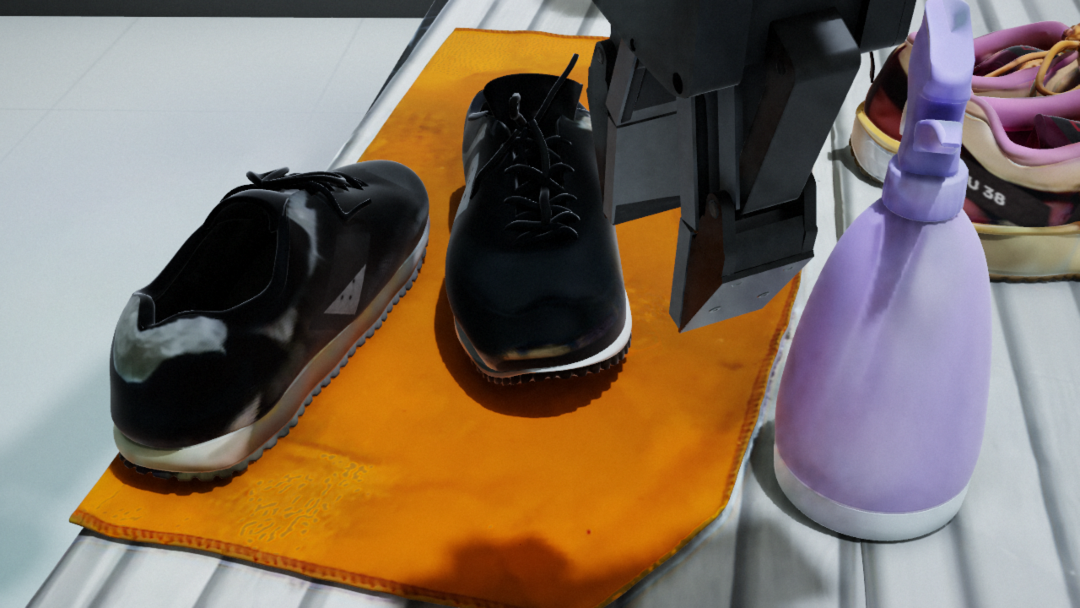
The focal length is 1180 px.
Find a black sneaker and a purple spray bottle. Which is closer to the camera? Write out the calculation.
Black sneaker: pixel (288, 312), depth ≈ 52.5 cm
Purple spray bottle: pixel (861, 397), depth ≈ 45.6 cm
Compare the depths: 45.6 < 52.5
Answer: purple spray bottle
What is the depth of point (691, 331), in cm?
61.3
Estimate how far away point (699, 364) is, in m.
0.59
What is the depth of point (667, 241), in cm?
68.5
